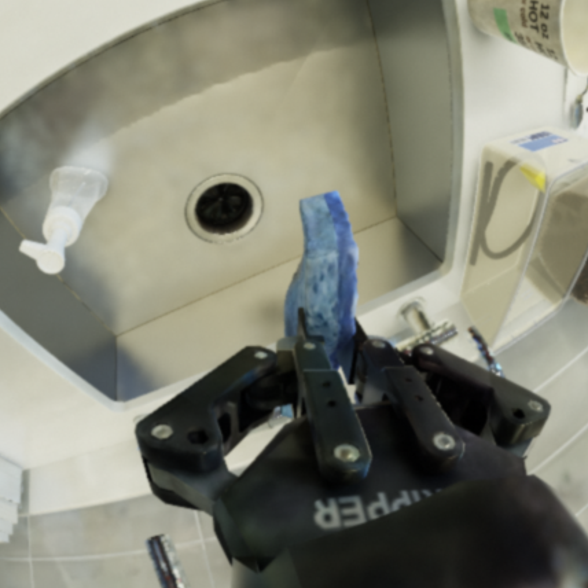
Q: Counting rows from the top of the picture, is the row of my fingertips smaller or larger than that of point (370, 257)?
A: The row number is larger for the fingertips.
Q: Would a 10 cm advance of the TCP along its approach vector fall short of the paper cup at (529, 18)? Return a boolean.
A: false
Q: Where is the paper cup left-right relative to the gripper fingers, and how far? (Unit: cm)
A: About 17.6 cm to the right, I think.
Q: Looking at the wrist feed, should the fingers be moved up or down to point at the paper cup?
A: The gripper should go up.
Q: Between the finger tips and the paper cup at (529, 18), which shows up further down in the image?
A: The finger tips are further down in the image.
